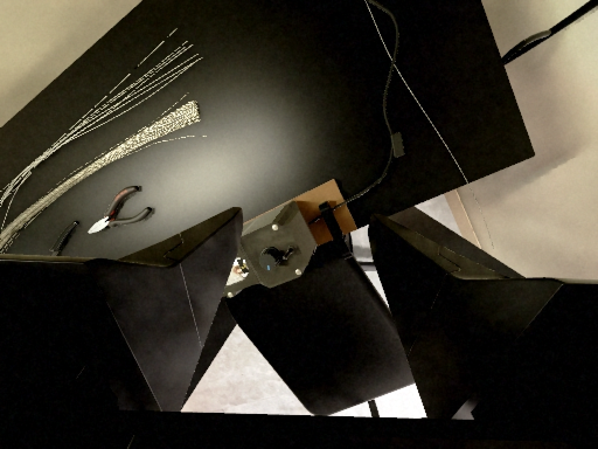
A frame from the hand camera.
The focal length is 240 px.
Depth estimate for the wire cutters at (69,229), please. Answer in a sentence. From the look of it, the wire cutters at (69,229) are 41.7 cm from the camera.
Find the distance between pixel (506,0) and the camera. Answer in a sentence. The distance from the camera to pixel (506,0) comes out to 36.6 cm.
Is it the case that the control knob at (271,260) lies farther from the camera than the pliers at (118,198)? No.
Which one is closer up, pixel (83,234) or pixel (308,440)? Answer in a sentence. In the comparison between pixel (83,234) and pixel (308,440), the closer to the camera is pixel (308,440).
